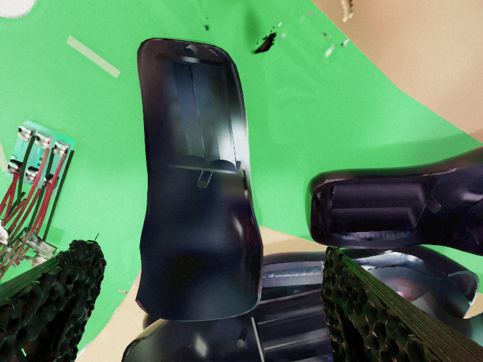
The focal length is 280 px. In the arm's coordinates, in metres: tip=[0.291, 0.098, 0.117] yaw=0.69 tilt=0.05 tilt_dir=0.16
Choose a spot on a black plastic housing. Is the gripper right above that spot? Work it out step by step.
Black plastic housing: at (200, 261)
Going straight down, the gripper lands at: (217, 169)
Error right in the picture ≈ -0.009 m
Error up in the picture ≈ -0.056 m
Picture right, in the arm's axes = (cos(yaw), sin(yaw)) = (cos(0.69), sin(0.69)) = (0.771, 0.637)
Picture up, in the arm's axes = (-sin(yaw), cos(yaw)) = (-0.637, 0.771)
Move = error right · picture right + error up · picture up = -0.009 · (0.771, 0.637) + (-0.056) · (-0.637, 0.771) = (0.029, -0.049) m
Goal = tip + move = (0.291, 0.098) + (0.029, -0.049) = (0.320, 0.049) m
Length of the move = √(0.029² + (-0.049)²) = 0.057 m
Lined up (within 0.02 m)? 0.057 ≥ 0.02, so no
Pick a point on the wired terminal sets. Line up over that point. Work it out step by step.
Wired terminal sets: at (49, 156)
Going straight down, the gripper lands at: (217, 169)
Error right in the picture ≈ -0.086 m
Error up in the picture ≈ 0.004 m
Picture right, in the arm's axes = (cos(yaw), sin(yaw)) = (cos(0.69), sin(0.69)) = (0.771, 0.637)
Picture up, in the arm's axes = (-sin(yaw), cos(yaw)) = (-0.637, 0.771)
Move = error right · picture right + error up · picture up = -0.086 · (0.771, 0.637) + 0.004 · (-0.637, 0.771) = (-0.069, -0.052) m
Goal = tip + move = (0.291, 0.098) + (-0.069, -0.052) = (0.222, 0.046) m
Length of the move = √((-0.069)² + (-0.052)²) = 0.086 m
Lined up before the move (within 0.02 m)? 0.086 ≥ 0.02, so no
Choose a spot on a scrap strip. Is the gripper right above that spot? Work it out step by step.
Scrap strip: at (100, 63)
Going straight down, the gripper lands at: (217, 169)
Error right in the picture ≈ -0.053 m
Error up in the picture ≈ 0.050 m
Picture right, in the arm's axes = (cos(yaw), sin(yaw)) = (cos(0.69), sin(0.69)) = (0.771, 0.637)
Picture up, in the arm's axes = (-sin(yaw), cos(yaw)) = (-0.637, 0.771)
Move = error right · picture right + error up · picture up = -0.053 · (0.771, 0.637) + 0.050 · (-0.637, 0.771) = (-0.073, 0.005) m
Goal = tip + move = (0.291, 0.098) + (-0.073, 0.005) = (0.218, 0.103) m
Length of the move = √((-0.073)² + 0.005²) = 0.073 m
Lined up (within 0.02 m)? 0.073 ≥ 0.02, so no
